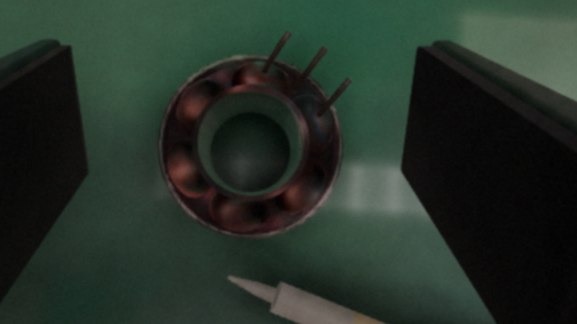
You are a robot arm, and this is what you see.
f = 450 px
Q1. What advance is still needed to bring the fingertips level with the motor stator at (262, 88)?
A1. Something like 1.4 centimetres.

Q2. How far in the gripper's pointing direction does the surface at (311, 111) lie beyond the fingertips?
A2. 1.4 centimetres in the pointing direction.

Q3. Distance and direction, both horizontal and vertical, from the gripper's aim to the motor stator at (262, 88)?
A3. You'd go 0.3 centimetres right and 0.0 centimetres up.

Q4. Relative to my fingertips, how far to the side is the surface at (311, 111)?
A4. Roughly 1.5 centimetres right for the surface at (311, 111).

